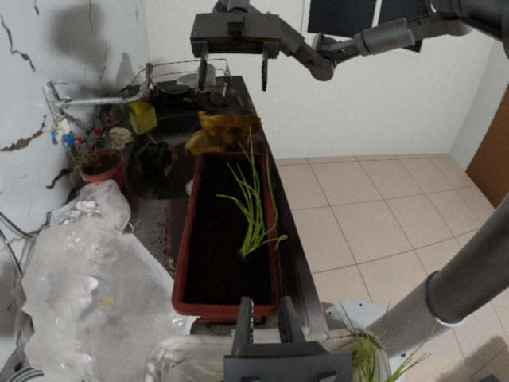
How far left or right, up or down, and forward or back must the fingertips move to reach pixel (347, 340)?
10.5 centimetres to the right, 11.3 centimetres down and 9.6 centimetres forward
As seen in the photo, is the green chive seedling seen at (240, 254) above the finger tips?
yes
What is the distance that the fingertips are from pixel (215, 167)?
39.2 centimetres
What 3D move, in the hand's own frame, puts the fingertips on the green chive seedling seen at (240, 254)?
2.7 centimetres to the left, 3.8 centimetres down and 21.3 centimetres forward
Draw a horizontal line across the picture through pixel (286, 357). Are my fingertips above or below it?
above
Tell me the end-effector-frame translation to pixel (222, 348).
4.3 centimetres to the left, 10.7 centimetres down and 8.6 centimetres forward
